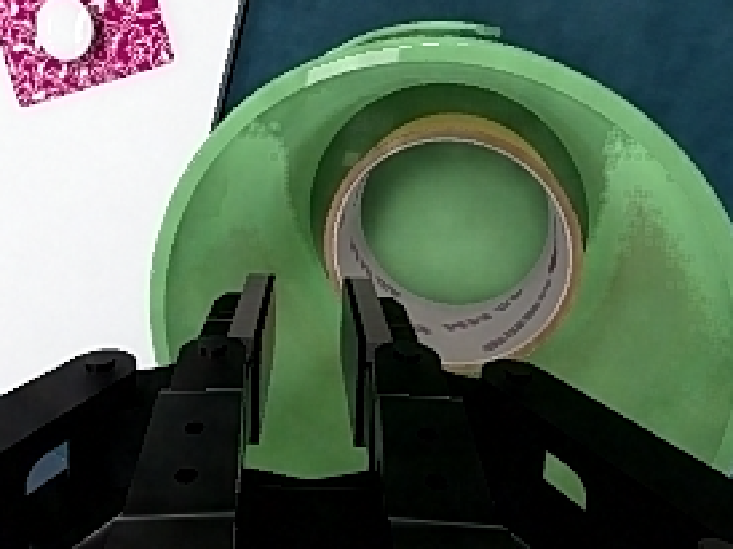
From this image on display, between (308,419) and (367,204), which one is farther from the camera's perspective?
(367,204)

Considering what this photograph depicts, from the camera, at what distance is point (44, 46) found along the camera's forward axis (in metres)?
0.250

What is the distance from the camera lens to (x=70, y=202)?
0.288m

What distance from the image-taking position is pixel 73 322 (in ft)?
1.018

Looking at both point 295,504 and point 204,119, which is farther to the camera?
point 204,119

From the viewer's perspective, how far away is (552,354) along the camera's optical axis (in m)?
0.247

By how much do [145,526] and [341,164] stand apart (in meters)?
0.209

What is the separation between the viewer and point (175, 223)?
0.513 ft

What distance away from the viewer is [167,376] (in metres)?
0.115

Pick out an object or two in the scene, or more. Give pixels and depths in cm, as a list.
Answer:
- yellow tape roll (544,285): 23.8 cm

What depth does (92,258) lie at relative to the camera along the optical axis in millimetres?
296

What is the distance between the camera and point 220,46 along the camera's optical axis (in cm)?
25.0

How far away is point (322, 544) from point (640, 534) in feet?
0.142

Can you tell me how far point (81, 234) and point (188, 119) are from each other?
82mm

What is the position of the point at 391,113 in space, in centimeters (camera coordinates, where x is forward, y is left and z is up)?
(25.0, -0.9, 7.0)

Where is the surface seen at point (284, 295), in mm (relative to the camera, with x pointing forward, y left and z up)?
(241, 33, -4)

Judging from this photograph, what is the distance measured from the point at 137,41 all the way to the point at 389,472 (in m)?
0.239

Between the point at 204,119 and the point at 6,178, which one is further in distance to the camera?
the point at 6,178
